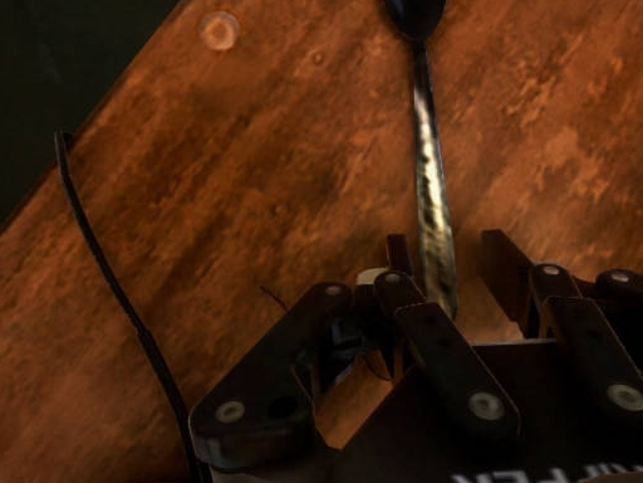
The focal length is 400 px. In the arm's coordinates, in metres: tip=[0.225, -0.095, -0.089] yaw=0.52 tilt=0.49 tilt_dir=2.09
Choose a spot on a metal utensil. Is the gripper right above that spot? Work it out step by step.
Metal utensil: at (403, 3)
Going straight down, the gripper lands at: (439, 252)
Offset right in the picture ≈ -0.009 m
Offset up in the picture ≈ 0.119 m
Picture right, in the arm's axes = (cos(yaw), sin(yaw)) = (cos(0.52), sin(0.52)) = (0.868, 0.497)
Picture up, in the arm's axes = (-sin(yaw), cos(yaw)) = (-0.497, 0.868)
Move = offset right × picture right + offset up × picture up = -0.009 × (0.868, 0.497) + 0.119 × (-0.497, 0.868) = (-0.067, 0.099) m
New position = tip + move = (0.225, -0.095) + (-0.067, 0.099) = (0.158, 0.004) m
Distance to move = √((-0.067)² + 0.099²) = 0.120 m
Lined up (within 0.02 m)? 0.120 ≥ 0.02, so no
